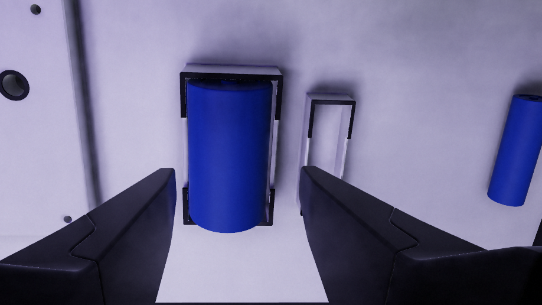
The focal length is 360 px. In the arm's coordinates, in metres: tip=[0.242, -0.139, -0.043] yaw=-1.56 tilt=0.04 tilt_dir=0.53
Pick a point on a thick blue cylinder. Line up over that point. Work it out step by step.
Thick blue cylinder: pixel (226, 133)
Spot straight below the gripper: (237, 151)
Gap right in the image ≈ -0.004 m
Gap up in the image ≈ 0.007 m
Image right, in the arm's axes = (cos(yaw), sin(yaw)) = (cos(-1.56), sin(-1.56)) = (0.011, -1.000)
Image up, in the arm's axes = (-sin(yaw), cos(yaw)) = (1.000, 0.011)
Move = gap right × image right + gap up × image up = -0.004 × (0.011, -1.000) + 0.007 × (1.000, 0.011) = (0.007, 0.004) m
Target = tip + move = (0.242, -0.139) + (0.007, 0.004) = (0.249, -0.135) m
Distance to move = √(0.007² + 0.004²) = 0.008 m
Already lined up (within 0.02 m)? 0.008 < 0.02, so yes
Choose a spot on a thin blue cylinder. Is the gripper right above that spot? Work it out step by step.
Thin blue cylinder: pixel (523, 127)
Spot straight below the gripper: (237, 151)
Gap right in the image ≈ 0.122 m
Gap up in the image ≈ 0.004 m
Image right, in the arm's axes = (cos(yaw), sin(yaw)) = (cos(-1.56), sin(-1.56)) = (0.011, -1.000)
Image up, in the arm's axes = (-sin(yaw), cos(yaw)) = (1.000, 0.011)
Move = gap right × image right + gap up × image up = 0.122 × (0.011, -1.000) + 0.004 × (1.000, 0.011) = (0.005, -0.122) m
Target = tip + move = (0.242, -0.139) + (0.005, -0.122) = (0.247, -0.261) m
Distance to move = √(0.005² + (-0.122)²) = 0.122 m
Lined up (within 0.02 m)? 0.122 ≥ 0.02, so no
